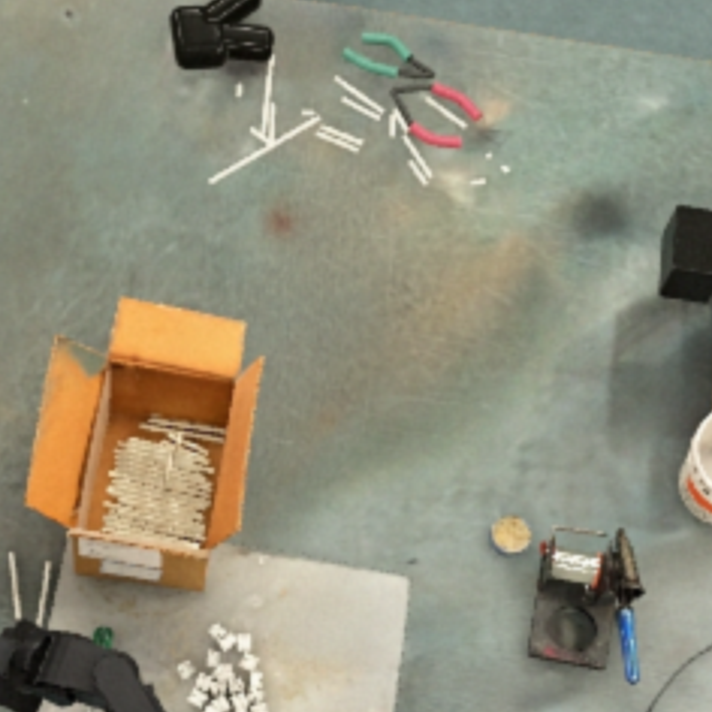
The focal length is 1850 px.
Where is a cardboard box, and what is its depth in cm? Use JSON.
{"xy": [79, 396], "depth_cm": 224.7}
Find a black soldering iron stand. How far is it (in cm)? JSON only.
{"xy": [574, 601], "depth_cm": 245.6}
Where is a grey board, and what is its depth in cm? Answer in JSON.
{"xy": [348, 689], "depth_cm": 237.5}
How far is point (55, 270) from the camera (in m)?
2.485
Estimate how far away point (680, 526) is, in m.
2.535
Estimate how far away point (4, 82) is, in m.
2.559
